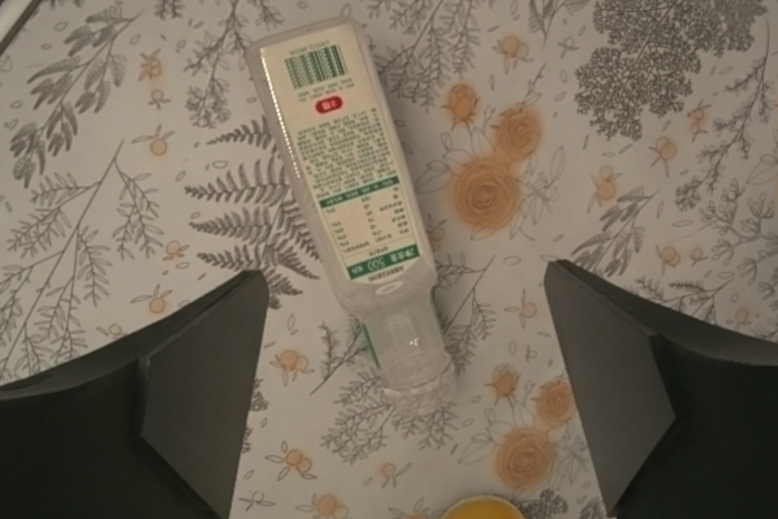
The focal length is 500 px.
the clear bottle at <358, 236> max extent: 20.1 cm.
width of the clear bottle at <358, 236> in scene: 5.4 cm.
